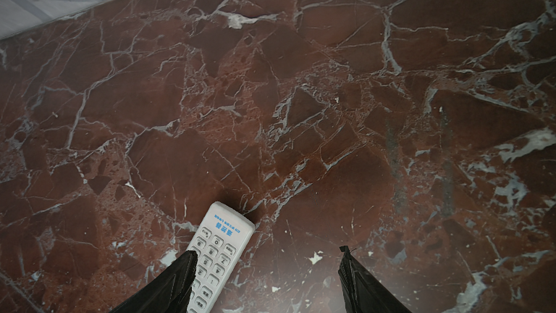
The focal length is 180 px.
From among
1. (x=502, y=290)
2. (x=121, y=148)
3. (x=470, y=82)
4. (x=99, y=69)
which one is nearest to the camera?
(x=502, y=290)

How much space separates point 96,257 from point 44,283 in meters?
0.07

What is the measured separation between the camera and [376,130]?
18.4 cm

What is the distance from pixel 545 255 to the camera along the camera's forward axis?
15.0 cm

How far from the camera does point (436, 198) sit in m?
0.17

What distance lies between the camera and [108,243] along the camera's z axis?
0.20 metres

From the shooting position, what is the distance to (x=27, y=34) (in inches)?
10.75

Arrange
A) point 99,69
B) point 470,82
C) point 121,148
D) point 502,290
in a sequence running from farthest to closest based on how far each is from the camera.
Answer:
point 99,69 > point 121,148 > point 470,82 > point 502,290

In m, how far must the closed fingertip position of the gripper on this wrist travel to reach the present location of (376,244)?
0.13

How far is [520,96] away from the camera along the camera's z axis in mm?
171

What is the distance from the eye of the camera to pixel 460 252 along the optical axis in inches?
6.22

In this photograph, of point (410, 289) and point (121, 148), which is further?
point (121, 148)

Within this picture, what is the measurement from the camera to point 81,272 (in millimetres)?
202

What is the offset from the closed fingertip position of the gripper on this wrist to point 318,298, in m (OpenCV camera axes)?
(0.043, 0.079, 0.076)

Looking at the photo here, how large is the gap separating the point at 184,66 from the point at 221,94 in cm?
6.8

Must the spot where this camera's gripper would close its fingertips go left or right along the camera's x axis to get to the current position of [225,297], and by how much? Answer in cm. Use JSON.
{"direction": "left", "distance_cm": 4.9}

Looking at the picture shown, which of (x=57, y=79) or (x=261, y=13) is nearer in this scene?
(x=261, y=13)

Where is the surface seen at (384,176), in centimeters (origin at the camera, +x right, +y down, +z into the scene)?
(10.6, 2.0, 17.6)

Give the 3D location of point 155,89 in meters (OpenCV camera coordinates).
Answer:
(-0.158, -0.086, 0.227)

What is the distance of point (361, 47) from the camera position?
200 millimetres

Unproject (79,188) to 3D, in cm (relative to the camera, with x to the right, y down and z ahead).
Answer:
(-24.8, 3.9, 22.0)

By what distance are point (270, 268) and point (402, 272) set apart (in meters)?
0.12

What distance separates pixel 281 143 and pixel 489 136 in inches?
7.92

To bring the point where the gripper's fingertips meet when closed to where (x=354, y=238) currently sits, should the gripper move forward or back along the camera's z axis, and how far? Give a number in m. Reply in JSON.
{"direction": "forward", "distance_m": 0.080}

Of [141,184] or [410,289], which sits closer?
[410,289]

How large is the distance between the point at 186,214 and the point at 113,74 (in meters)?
0.22
